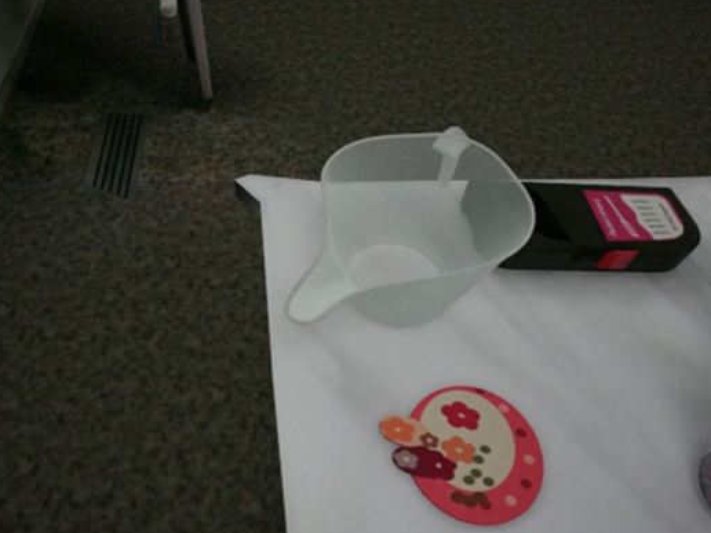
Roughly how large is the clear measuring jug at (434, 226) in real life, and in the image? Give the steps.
Real size ~ 17.0 cm
Endpoints: (326, 225), (533, 228)
Size in pixels = sqrt((533 - 326)**2 + (228 - 225)**2) = 207 px
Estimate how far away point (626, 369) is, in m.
0.523
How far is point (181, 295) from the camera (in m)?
1.493
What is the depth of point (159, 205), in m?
1.684
